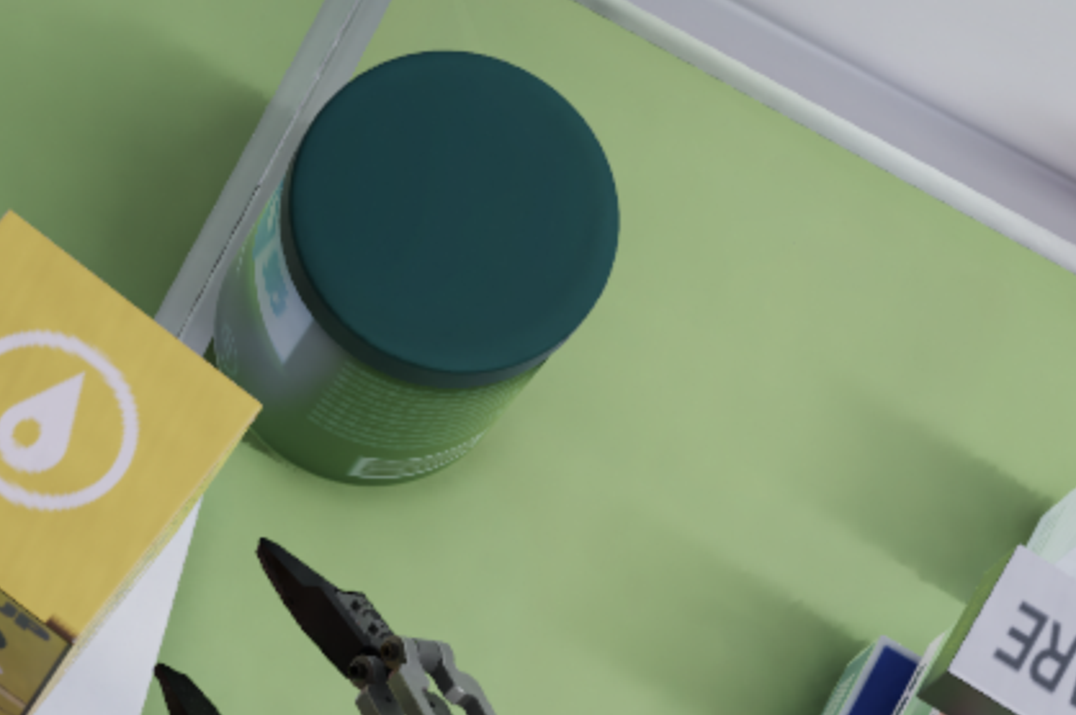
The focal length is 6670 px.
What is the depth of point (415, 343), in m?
2.054
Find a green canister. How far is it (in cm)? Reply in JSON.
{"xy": [415, 230], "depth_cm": 206.4}
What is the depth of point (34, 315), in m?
1.987
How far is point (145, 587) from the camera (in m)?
2.139
